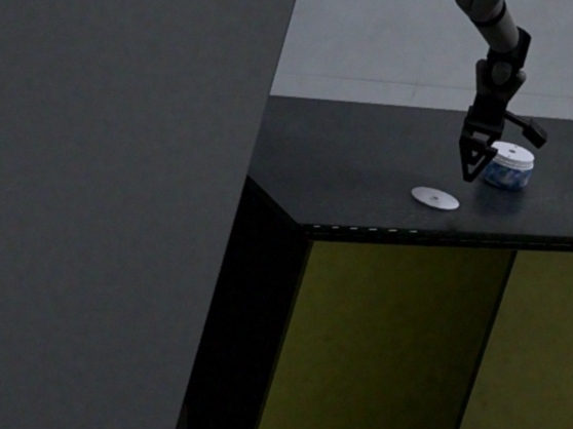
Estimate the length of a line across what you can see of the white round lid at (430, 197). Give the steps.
Physical size ≈ 8.4 cm
Endpoints: (411, 192), (458, 204)
Size in the image = √((458 - 411)² + (204 - 192)²) = 49 px
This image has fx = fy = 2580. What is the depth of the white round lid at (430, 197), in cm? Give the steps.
Depth = focal length · physical size / size in the image = 2580 · 8.4 / 49 = 442.3 cm
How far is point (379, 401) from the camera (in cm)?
446.0
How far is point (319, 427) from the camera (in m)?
4.416
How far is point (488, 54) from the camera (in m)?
4.265
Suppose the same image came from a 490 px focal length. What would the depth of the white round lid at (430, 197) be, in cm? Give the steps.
Depth = focal length · physical size / size in the image = 490 · 8.4 / 49 = 84.0 cm
